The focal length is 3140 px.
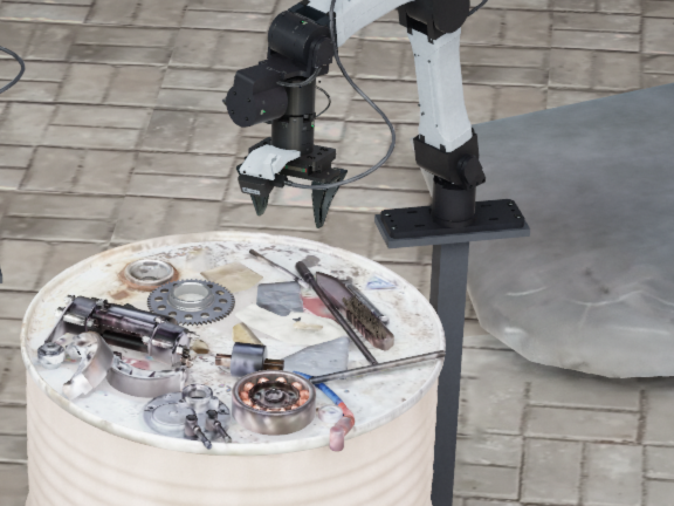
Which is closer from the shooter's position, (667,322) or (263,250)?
(263,250)

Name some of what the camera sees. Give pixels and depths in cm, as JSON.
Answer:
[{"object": "black starter motor", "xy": [153, 329], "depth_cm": 412.7}, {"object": "toothed metal gear", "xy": [179, 307], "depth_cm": 426.1}, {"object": "round grey metal cap", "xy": [171, 271], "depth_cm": 434.5}, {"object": "grey sandpaper", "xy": [269, 300], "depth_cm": 429.2}, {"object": "tan scrap", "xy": [231, 272], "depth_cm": 435.8}]

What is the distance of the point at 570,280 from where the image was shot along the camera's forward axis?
19.172 feet

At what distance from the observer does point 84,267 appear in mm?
4354

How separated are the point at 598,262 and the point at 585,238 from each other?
0.11m

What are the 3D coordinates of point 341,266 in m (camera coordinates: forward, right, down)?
(4.391, 0.006, 0.019)

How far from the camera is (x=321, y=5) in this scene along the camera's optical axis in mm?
4124

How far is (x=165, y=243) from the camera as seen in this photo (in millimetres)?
4425

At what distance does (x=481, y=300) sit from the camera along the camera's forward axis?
19.379 ft

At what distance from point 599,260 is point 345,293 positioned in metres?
1.68

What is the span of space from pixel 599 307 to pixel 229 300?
62.51 inches

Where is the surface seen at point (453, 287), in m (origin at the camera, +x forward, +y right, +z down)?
(4.544, 0.168, 0.050)

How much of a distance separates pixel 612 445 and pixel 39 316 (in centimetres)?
167.3

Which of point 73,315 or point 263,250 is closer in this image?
point 73,315

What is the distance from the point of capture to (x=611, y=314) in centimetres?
572.4

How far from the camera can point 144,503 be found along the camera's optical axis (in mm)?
4030

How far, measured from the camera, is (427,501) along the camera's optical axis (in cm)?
426.9

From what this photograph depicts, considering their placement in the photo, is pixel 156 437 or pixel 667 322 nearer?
pixel 156 437
